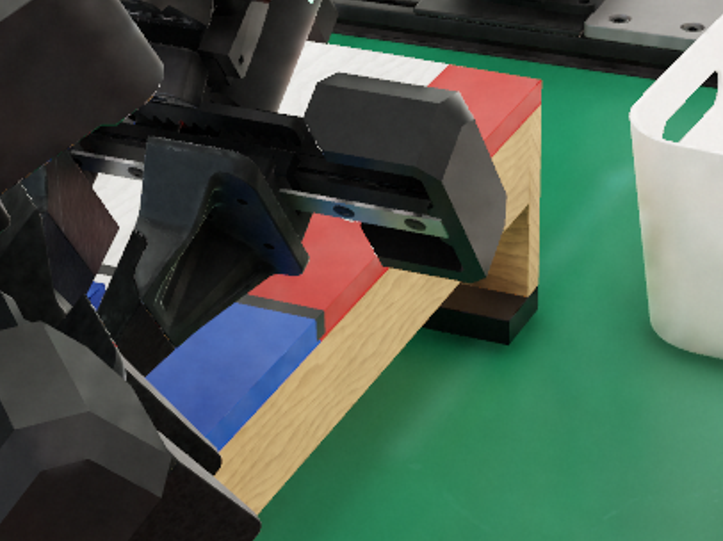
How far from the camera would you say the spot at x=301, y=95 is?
90.7cm
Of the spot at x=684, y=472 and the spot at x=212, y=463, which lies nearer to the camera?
the spot at x=212, y=463
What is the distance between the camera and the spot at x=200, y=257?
71.0cm
